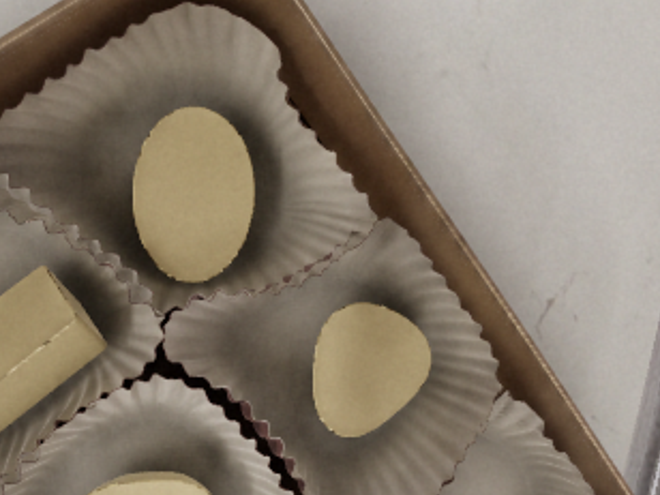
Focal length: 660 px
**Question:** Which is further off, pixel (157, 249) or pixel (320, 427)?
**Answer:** Pixel (320, 427)

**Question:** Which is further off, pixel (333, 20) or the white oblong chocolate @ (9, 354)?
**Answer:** Pixel (333, 20)

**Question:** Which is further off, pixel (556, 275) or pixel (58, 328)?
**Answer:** Pixel (556, 275)

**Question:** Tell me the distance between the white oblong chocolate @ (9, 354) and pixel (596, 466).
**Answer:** Around 139 mm

